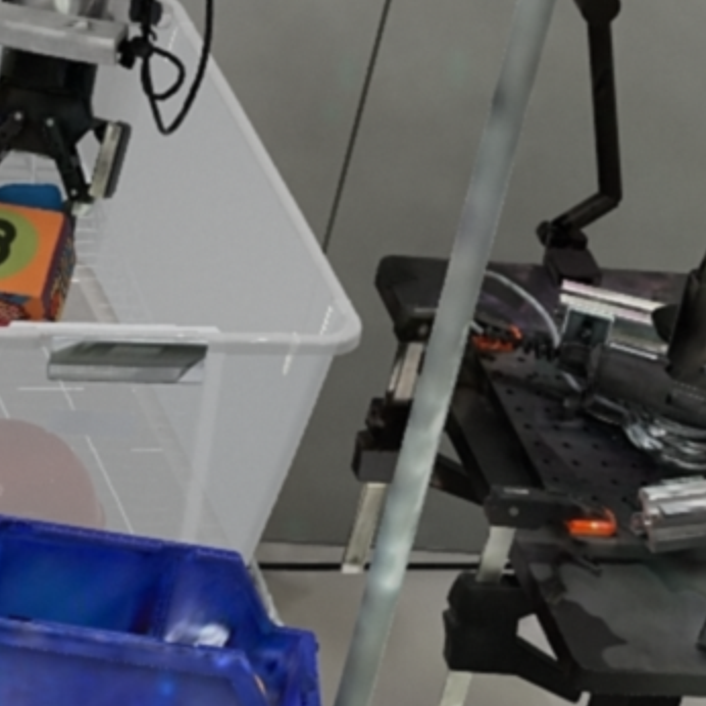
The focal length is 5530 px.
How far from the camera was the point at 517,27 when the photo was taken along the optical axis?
12.126ft

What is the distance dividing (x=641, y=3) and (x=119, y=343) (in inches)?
59.24

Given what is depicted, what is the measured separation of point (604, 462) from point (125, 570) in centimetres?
54.7

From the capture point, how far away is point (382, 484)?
4584mm

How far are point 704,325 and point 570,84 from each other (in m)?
1.485

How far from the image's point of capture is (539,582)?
167.88 inches

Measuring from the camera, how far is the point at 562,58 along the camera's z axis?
5.418 m

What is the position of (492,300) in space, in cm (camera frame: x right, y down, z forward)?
(11.7, -4.3, 462.9)

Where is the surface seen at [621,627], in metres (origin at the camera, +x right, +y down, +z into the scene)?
(0.206, 0.210, 4.235)

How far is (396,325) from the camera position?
4499mm

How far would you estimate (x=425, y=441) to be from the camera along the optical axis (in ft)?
12.654

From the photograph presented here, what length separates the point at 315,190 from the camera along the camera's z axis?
5.436 metres

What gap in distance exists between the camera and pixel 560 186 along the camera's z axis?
216.51 inches
